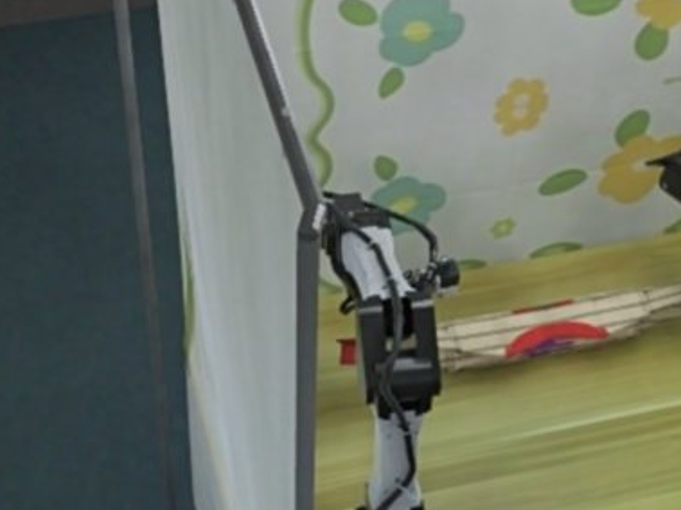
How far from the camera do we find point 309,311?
1.151 m

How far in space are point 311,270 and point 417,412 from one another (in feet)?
2.816

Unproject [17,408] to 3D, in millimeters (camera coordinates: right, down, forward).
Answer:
(-642, 306, 3276)

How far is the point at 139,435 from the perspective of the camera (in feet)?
10.631

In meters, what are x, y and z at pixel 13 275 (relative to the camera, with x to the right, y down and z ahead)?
(-0.692, 0.045, 3.503)

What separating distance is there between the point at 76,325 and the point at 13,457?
33.9 centimetres

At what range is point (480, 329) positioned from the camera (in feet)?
7.854

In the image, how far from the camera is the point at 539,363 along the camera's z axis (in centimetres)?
244.9

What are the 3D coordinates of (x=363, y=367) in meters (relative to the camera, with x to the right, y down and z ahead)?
(0.027, 0.131, 1.904)

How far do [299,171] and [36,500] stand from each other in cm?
214.7

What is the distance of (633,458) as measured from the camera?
7.676 feet

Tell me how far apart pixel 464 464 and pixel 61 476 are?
1114 mm

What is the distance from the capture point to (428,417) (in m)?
2.379

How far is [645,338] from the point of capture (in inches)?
97.88

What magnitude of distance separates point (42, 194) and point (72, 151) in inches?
5.72

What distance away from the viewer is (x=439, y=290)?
223.3 centimetres

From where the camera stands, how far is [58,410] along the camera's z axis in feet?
10.748
